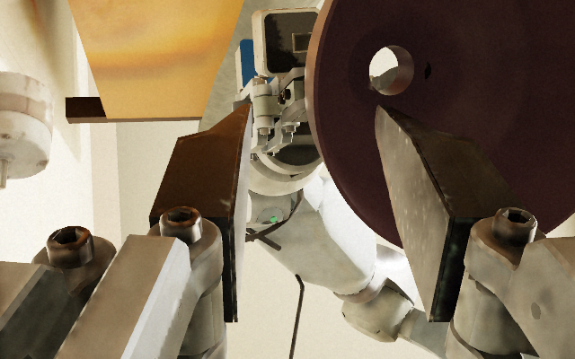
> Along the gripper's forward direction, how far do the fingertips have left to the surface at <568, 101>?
5.6 centimeters
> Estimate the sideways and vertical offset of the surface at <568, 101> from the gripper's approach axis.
9.5 centimeters to the right, 1.9 centimeters down
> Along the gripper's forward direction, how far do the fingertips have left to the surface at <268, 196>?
25.0 centimeters
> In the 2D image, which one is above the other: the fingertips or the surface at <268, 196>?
the fingertips
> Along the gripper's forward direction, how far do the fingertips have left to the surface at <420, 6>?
8.7 centimeters
